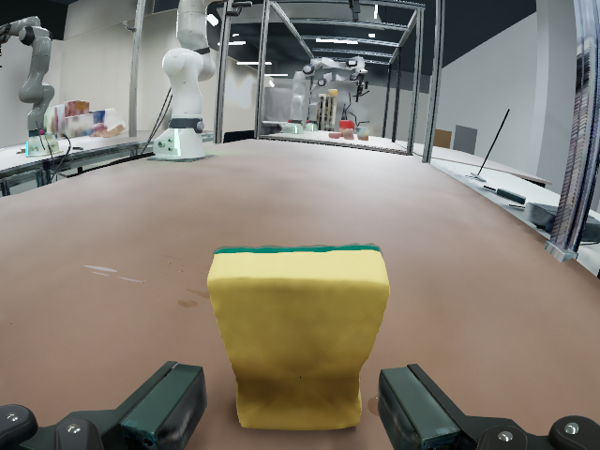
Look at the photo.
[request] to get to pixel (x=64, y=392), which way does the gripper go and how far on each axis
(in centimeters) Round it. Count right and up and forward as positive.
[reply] [-14, -4, +2]
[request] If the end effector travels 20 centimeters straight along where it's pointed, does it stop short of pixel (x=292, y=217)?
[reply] Yep
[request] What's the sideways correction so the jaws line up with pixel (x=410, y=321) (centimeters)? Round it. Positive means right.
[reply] +10
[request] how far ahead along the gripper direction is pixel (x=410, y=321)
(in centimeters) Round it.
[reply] 13
